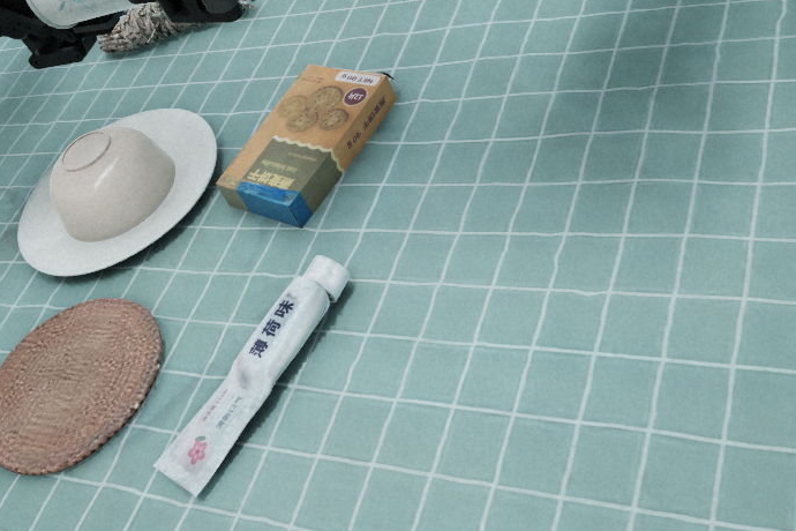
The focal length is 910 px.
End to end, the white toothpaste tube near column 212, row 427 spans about 163mm.
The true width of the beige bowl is 109mm.
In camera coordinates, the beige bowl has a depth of 782mm.
